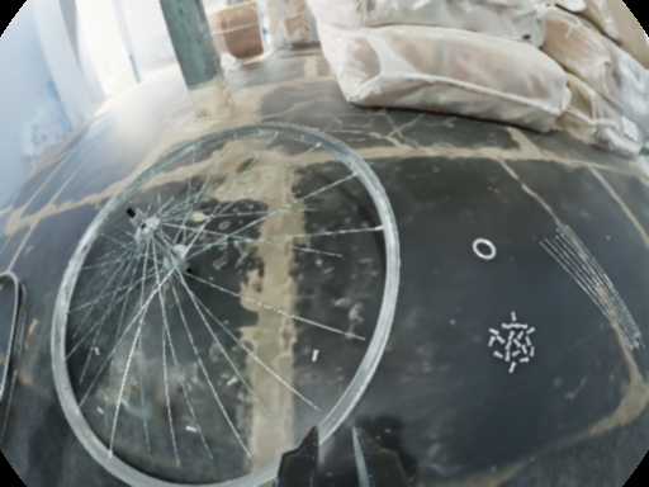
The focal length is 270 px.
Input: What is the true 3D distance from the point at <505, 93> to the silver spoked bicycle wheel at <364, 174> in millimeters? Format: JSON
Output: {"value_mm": 634}
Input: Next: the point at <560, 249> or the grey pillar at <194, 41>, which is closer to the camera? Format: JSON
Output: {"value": "point at <560, 249>"}
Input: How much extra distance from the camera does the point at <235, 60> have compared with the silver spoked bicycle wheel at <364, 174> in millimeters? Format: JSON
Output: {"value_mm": 969}
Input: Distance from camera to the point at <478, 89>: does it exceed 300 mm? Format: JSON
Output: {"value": true}
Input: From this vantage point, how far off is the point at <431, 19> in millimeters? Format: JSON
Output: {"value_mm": 501}
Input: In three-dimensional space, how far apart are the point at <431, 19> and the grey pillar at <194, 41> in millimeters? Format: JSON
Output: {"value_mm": 702}
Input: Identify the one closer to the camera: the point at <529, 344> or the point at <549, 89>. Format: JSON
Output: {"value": "point at <529, 344>"}
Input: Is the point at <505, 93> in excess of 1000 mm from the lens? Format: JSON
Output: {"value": false}
